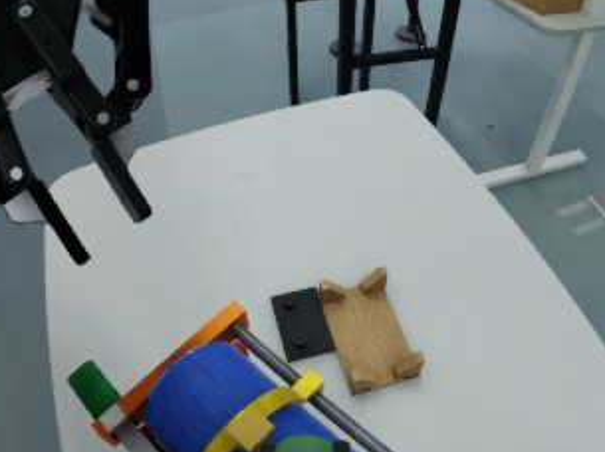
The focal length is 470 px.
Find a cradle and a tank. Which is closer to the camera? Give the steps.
Cradle: pixel (348, 332), depth ≈ 48.6 cm
Tank: pixel (203, 383), depth ≈ 20.9 cm
Depths: 20.9 < 48.6
Closer: tank
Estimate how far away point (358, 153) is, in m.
0.66
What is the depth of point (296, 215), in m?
0.59
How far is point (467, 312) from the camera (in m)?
0.51
